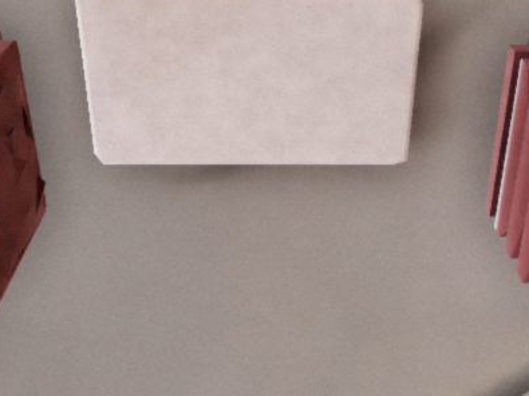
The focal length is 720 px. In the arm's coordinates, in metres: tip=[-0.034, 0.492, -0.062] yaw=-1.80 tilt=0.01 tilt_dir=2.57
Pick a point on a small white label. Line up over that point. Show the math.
Small white label: pixel (208, 47)
Spot straight below the gripper: (269, 82)
Error right in the picture ≈ -0.008 m
Error up in the picture ≈ 0.004 m
Picture right, in the arm's axes = (cos(yaw), sin(yaw)) = (cos(-1.80), sin(-1.80)) = (-0.227, -0.974)
Picture up, in the arm's axes = (-sin(yaw), cos(yaw)) = (0.974, -0.227)
Move = error right · picture right + error up · picture up = -0.008 · (-0.227, -0.974) + 0.004 · (0.974, -0.227) = (0.006, 0.007) m
Target = tip + move = (-0.034, 0.492) + (0.006, 0.007) = (-0.028, 0.499) m
Length of the move = √(0.006² + 0.007²) = 0.009 m
Lined up already (within 0.02 m)? 0.009 < 0.02, so yes
